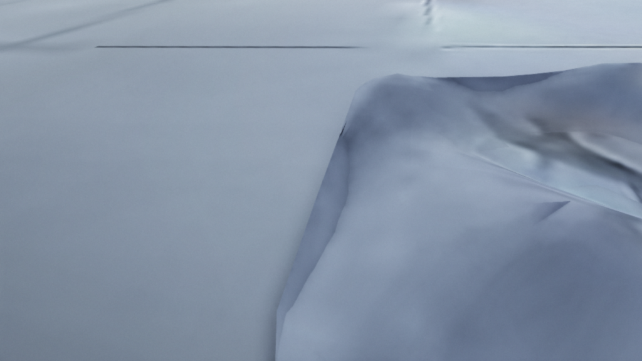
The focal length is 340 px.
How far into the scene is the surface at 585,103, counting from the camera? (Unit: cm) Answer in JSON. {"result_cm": 14.3}
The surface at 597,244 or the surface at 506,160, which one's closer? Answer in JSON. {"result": "surface at 597,244"}
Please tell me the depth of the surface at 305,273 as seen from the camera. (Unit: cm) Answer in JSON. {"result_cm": 7.8}
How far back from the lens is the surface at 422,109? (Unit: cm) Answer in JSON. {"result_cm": 13.9}
